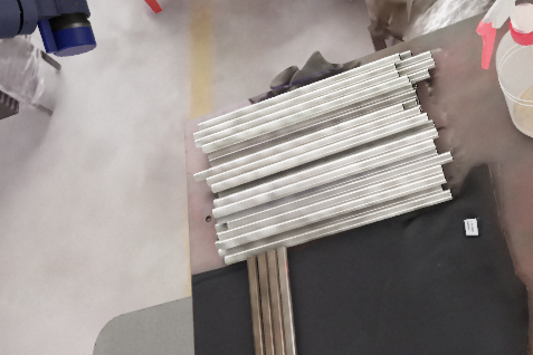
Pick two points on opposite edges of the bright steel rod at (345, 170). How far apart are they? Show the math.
True size ≈ 35.1 cm
Endpoints: (213, 214), (434, 142)
Size in the image = √((434 − 213)² + (214 − 142)²) = 232 px
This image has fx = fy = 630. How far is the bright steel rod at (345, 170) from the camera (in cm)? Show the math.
Distance = focal length × true size / size in the image = 630 × 35.1 / 232 = 95.3 cm
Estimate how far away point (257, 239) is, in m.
0.93
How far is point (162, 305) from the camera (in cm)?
142.5
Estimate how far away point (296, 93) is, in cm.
99.1
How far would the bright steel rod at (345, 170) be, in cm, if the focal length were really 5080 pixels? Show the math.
Distance = focal length × true size / size in the image = 5080 × 35.1 / 232 = 768.6 cm
